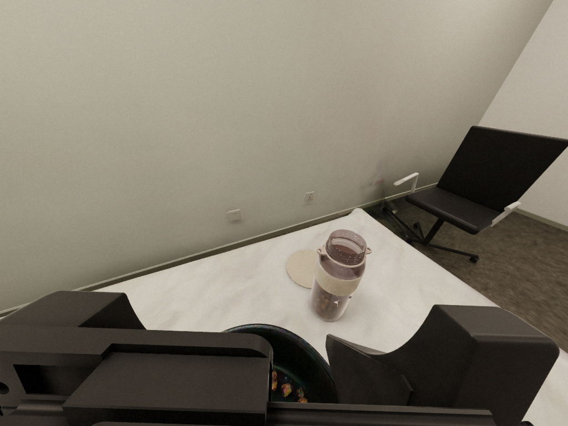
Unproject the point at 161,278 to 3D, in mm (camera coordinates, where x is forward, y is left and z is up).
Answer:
(438, 300, -161)

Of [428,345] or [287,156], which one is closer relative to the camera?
[428,345]

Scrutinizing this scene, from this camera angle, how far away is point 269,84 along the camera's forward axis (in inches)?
38.76

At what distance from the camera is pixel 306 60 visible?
1.004 metres

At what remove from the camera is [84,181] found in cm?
84.4

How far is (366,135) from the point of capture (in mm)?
1515

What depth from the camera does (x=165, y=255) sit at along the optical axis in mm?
1247

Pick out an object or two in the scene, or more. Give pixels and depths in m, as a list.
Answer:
- clear bottle [337, 275]: 0.287 m
- office chair [493, 162]: 1.194 m

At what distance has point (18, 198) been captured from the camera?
2.544 ft

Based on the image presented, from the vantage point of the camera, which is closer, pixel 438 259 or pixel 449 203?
pixel 449 203

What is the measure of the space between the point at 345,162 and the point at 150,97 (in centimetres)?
137.6

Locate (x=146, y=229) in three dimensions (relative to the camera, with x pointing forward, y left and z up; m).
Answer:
(1.094, 0.841, -0.103)

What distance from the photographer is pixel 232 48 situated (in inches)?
32.92

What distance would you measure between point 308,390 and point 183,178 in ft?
3.613

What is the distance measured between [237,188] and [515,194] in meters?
1.793

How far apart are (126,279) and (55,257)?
363 millimetres

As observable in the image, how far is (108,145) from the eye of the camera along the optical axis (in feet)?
2.678

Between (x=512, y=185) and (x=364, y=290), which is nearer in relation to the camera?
(x=364, y=290)
